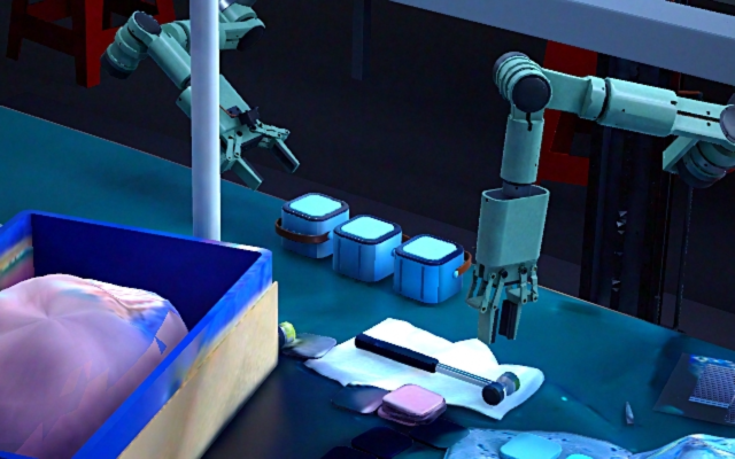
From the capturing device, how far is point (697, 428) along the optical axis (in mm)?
2632

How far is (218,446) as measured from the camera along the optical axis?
8.403ft

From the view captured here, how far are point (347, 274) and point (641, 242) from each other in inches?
29.41

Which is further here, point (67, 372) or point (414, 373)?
point (414, 373)

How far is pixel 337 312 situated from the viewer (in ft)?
9.567

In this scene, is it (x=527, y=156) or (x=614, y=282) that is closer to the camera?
(x=527, y=156)

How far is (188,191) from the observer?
331.0 cm

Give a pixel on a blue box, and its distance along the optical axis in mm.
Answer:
(426, 281), 2928 mm

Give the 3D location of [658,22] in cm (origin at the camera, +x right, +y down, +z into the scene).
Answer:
(21.7, -15.4, 148.8)

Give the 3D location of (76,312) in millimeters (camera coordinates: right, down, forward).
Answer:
(-366, 105, 2514)

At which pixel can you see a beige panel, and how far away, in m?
[245,364], 2.642 m

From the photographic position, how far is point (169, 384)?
240.7cm

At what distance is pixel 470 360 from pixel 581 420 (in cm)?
20.8

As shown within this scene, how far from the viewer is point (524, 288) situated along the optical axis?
8.701 feet

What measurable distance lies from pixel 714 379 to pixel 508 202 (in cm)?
42.4

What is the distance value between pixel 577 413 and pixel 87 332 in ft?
2.179

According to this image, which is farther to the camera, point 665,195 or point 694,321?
point 694,321

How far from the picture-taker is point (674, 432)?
2.623m

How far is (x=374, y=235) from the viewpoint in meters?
2.995
